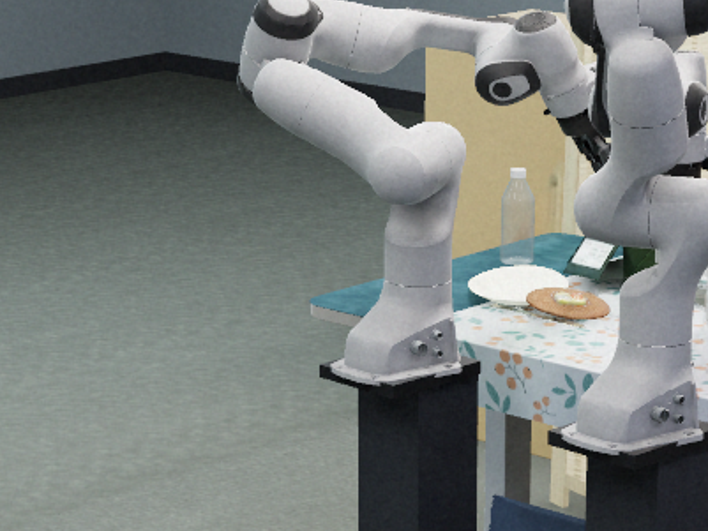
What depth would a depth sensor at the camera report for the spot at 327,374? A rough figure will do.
4.3 m
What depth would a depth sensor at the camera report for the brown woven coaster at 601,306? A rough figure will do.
4.6 m
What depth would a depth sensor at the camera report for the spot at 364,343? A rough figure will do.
4.2 m
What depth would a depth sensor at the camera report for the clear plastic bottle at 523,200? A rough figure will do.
5.0 m
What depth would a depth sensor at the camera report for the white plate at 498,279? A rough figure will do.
4.8 m
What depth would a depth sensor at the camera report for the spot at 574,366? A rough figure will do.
4.3 m
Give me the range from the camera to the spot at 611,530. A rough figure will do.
4.0 m
